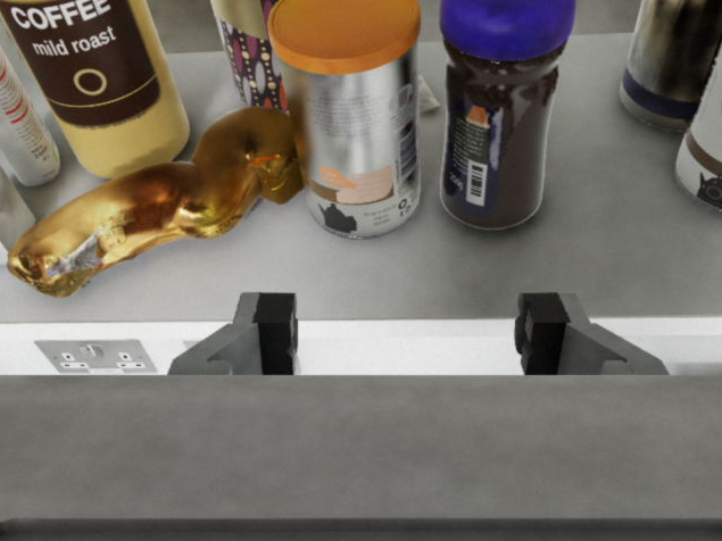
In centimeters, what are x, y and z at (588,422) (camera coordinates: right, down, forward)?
(4.2, 2.8, 13.1)

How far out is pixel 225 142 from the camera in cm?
42.6

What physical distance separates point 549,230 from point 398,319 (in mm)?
110

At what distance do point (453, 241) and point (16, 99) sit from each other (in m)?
0.287

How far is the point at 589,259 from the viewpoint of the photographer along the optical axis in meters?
0.404

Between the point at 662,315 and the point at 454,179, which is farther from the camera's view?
the point at 454,179

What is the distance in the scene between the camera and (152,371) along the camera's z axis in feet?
3.225

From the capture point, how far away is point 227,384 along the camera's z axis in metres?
0.141

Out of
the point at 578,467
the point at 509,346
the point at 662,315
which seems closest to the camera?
the point at 578,467

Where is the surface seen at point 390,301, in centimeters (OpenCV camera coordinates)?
(1.7, 1.8, 39.8)

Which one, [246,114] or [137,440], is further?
[246,114]

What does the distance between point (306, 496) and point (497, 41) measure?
0.256 metres

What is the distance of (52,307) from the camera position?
41.6cm

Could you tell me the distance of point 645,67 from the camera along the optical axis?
446mm

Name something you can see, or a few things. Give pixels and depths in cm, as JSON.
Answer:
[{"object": "dark jar", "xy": [507, 121], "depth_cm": 35.6}]

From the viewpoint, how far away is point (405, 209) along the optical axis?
421mm

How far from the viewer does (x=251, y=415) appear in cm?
13.3

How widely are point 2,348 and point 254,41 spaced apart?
2.279 ft
